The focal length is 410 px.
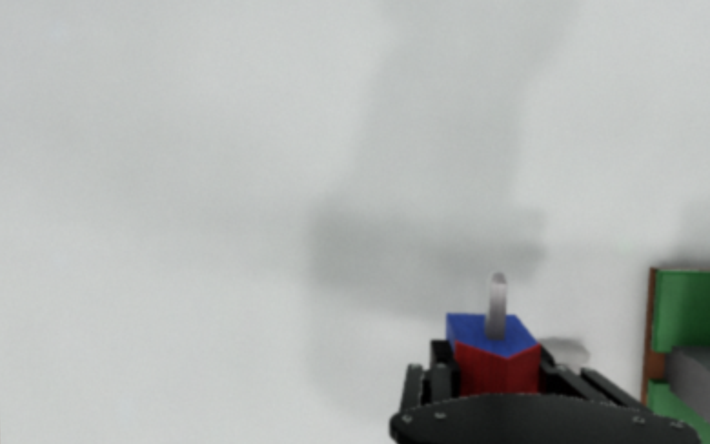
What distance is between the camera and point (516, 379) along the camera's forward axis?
160 millimetres

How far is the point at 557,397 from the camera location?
0.14m

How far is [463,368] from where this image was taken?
17.0 cm

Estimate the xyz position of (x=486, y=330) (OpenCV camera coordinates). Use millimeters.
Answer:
(59, 45, 174)

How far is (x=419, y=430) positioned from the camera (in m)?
0.12

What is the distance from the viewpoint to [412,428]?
0.12 meters

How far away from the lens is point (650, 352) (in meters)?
0.23

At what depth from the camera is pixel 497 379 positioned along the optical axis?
16.0cm

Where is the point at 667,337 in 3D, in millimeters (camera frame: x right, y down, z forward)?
(177, 63, 220)

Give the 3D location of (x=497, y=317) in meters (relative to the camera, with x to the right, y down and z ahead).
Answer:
(0.062, 0.039, 0.170)

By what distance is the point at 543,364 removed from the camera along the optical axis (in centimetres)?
16.7

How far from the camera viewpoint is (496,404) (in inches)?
5.26
